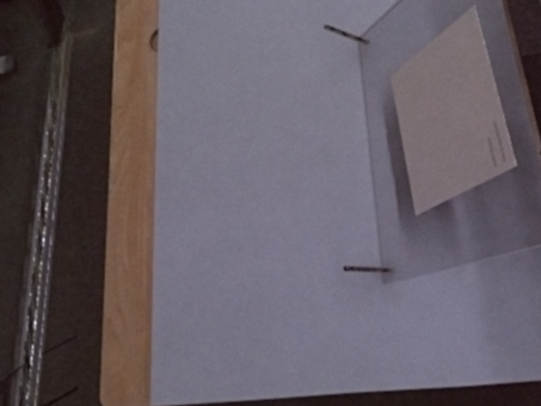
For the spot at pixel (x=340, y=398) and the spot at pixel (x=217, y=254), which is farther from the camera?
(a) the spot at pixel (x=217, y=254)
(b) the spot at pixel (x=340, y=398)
b
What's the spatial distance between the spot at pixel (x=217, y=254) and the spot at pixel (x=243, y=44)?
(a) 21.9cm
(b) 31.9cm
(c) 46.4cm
b
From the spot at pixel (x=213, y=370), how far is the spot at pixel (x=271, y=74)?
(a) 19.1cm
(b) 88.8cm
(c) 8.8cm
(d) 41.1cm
d
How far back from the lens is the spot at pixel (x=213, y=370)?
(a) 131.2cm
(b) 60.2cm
b
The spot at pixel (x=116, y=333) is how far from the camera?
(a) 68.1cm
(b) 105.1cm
a
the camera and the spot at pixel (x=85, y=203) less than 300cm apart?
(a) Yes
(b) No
a
